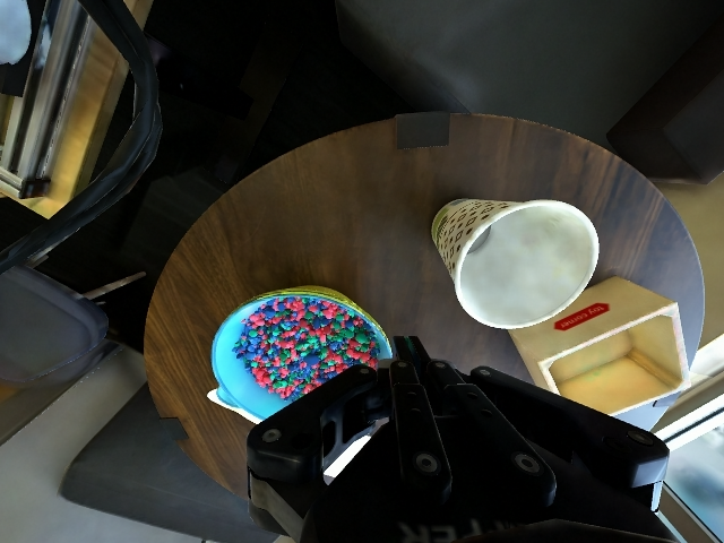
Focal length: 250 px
**Question:** Could you estimate how far the white cup at x=541, y=247 is from the camera?
**Answer:** About 0.196 m

**Question:** Checking: how far is the bowl at x=246, y=393 from my camera right now?
**Answer:** About 0.271 m

**Question:** What's the depth of the spot at x=209, y=252 in this frame?
**Answer:** About 0.270 m

**Question:** Order the spot at x=45, y=369 and the spot at x=454, y=347 by distance to the camera: which is closest?
**Answer:** The spot at x=454, y=347

**Question:** The spot at x=243, y=427 is how far from the camera?
**Answer:** About 0.386 m

